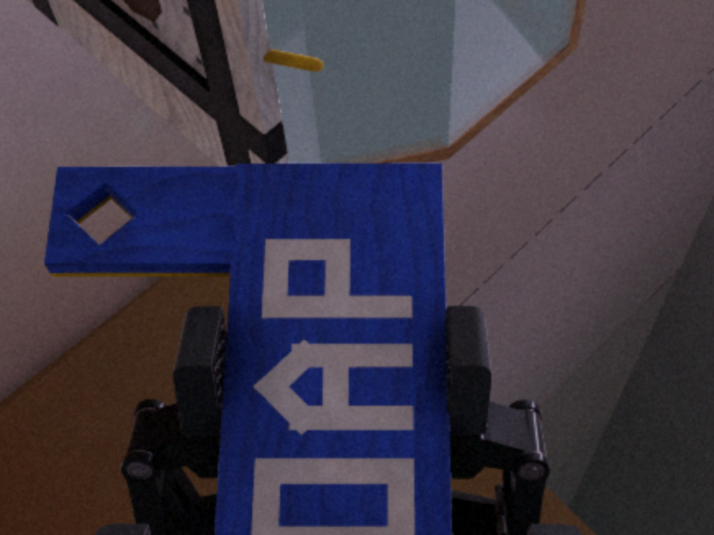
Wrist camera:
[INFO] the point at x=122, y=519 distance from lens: 103cm
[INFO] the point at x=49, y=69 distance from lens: 84cm
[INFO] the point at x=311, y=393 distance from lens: 21cm
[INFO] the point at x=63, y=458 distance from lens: 104cm
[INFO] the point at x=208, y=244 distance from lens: 23cm
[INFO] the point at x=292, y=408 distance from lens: 21cm
